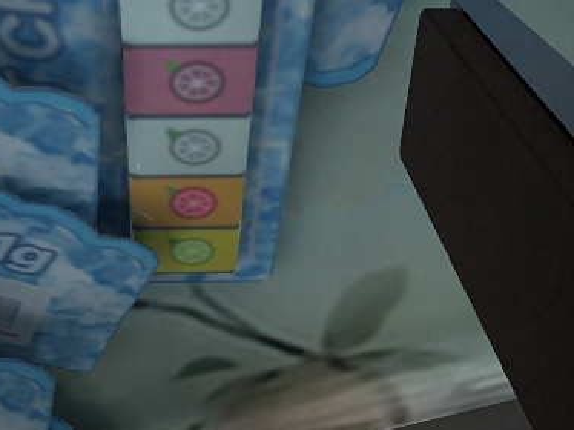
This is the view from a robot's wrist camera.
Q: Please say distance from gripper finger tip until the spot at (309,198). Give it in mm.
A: About 139 mm from the spot at (309,198).
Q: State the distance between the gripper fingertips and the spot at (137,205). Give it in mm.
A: Something like 111 mm.
